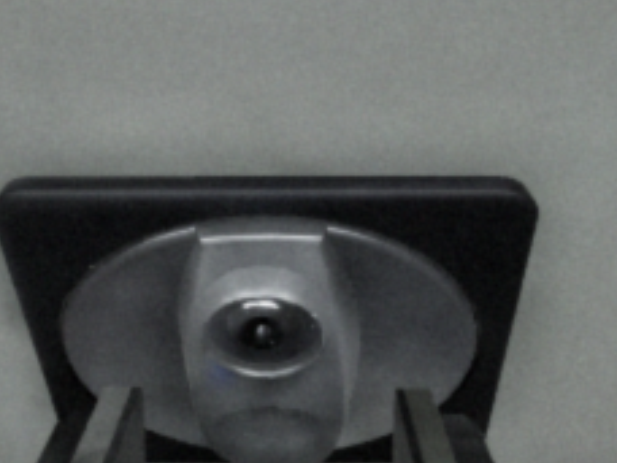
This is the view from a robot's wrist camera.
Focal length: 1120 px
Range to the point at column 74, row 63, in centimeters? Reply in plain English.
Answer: Seen from the camera, the point at column 74, row 63 lies at a depth of 15.7 cm.
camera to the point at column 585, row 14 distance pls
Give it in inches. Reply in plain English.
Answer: The distance from the camera to the point at column 585, row 14 is 5.9 in.
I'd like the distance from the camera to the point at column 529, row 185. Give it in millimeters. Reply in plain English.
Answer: The distance from the camera to the point at column 529, row 185 is 177 mm.
